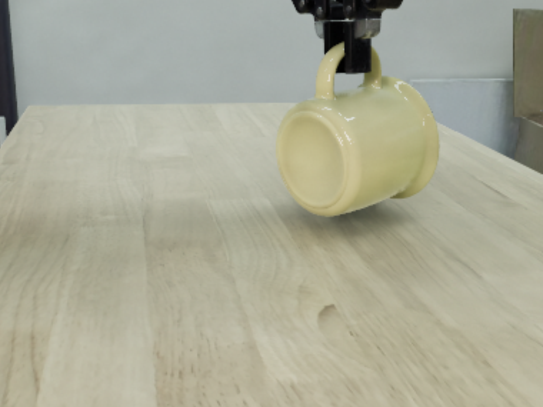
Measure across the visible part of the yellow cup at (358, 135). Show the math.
Actual span ≈ 11.9 cm
Endpoints: (296, 199), (409, 85)
Apparent span = sqrt((409 - 296)^2 + (199 - 85)^2) = 161 px
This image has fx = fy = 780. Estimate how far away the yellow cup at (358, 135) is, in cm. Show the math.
Distance = focal length * actual span / apparent span = 780 * 11.9 / 161 = 57.7 cm
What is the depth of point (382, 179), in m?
0.547
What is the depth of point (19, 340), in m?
0.389
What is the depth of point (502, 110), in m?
2.152
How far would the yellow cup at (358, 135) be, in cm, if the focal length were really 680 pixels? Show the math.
Distance = focal length * actual span / apparent span = 680 * 11.9 / 161 = 50.3 cm
